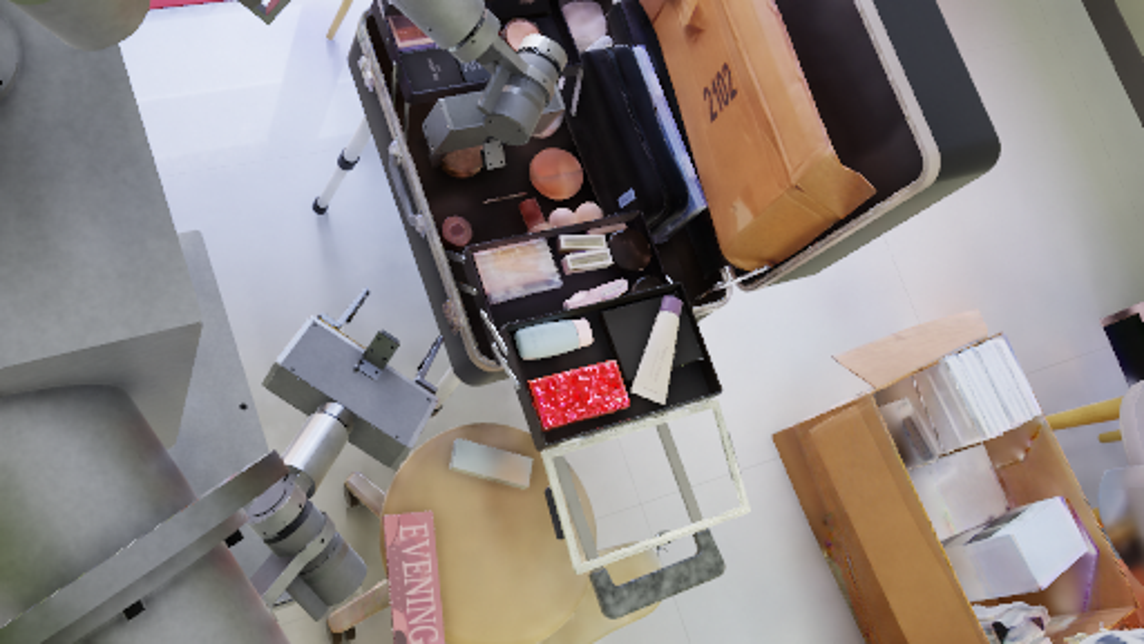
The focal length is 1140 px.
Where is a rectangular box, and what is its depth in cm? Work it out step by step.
Position in the image: (519, 470)
Edges: (451, 453), (529, 473)
Size in pixels = sqrt((529 - 451)**2 + (473 - 453)**2) = 81 px
Physical size ~ 11.6 cm
Depth = focal length * physical size / size in pixels = 1140 * 11.6 / 81 = 163.3 cm
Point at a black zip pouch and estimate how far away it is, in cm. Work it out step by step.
Position in the image: (608, 97)
Edges: (585, 49), (657, 232)
Size in pixels = sqrt((657 - 585)**2 + (232 - 49)**2) = 197 px
Physical size ~ 27.5 cm
Depth = focal length * physical size / size in pixels = 1140 * 27.5 / 197 = 159.1 cm
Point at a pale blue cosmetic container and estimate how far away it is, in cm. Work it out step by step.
Position in the image: (559, 334)
Edges: (516, 346), (578, 333)
Size in pixels = sqrt((578 - 516)**2 + (346 - 333)**2) = 63 px
Physical size ~ 8.3 cm
Depth = focal length * physical size / size in pixels = 1140 * 8.3 / 63 = 150.2 cm
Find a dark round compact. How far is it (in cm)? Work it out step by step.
Position in the image: (622, 249)
Edges: (611, 268), (643, 236)
Size in pixels = sqrt((643 - 611)**2 + (268 - 236)**2) = 45 px
Physical size ~ 6.4 cm
Depth = focal length * physical size / size in pixels = 1140 * 6.4 / 45 = 162.1 cm
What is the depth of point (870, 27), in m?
1.296
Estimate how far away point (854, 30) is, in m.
1.386
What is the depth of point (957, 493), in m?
2.168
